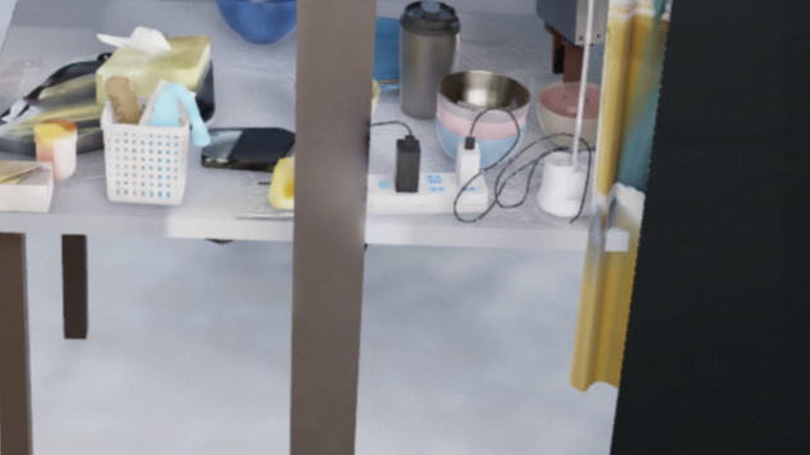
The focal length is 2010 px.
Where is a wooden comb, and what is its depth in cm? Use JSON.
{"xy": [115, 87], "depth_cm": 260.1}
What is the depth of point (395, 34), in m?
3.07
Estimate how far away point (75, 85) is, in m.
2.85
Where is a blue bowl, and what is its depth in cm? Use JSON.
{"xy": [248, 8], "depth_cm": 298.7}
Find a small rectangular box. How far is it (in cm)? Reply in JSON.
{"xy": [7, 184], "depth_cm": 256.8}
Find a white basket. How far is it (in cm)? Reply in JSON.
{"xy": [124, 192], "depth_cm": 261.7}
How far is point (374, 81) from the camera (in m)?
2.83
